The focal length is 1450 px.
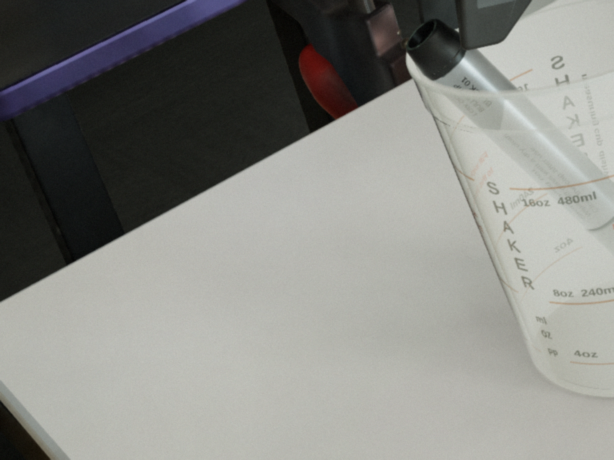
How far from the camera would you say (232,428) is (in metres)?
0.491

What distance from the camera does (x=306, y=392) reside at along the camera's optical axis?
0.497 m

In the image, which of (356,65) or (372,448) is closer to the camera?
(372,448)

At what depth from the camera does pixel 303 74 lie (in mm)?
824

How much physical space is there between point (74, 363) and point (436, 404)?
0.161 m

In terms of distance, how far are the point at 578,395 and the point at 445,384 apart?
0.153ft

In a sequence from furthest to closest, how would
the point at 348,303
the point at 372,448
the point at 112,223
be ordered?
the point at 112,223, the point at 348,303, the point at 372,448

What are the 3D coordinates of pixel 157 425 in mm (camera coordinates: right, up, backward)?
(-52, -68, -507)

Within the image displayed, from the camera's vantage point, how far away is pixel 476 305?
512mm

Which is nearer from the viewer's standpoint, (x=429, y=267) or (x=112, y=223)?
(x=429, y=267)

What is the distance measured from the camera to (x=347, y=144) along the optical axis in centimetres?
65.9

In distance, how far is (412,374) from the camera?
48.7 centimetres

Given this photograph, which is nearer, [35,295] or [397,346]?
[397,346]

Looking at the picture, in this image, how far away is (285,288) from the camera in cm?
56.2

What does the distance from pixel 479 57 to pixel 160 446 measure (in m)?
0.177

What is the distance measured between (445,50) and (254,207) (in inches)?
9.24

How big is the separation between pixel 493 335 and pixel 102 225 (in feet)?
4.823

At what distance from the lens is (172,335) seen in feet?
1.830

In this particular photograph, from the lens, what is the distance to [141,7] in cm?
74.8

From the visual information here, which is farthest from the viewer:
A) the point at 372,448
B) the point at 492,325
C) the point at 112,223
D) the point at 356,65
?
the point at 112,223

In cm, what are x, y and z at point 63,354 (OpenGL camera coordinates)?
(-9.5, -4.9, -57.0)

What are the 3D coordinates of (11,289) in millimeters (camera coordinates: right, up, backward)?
(-472, -95, -2321)

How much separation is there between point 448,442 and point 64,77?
1.139 feet
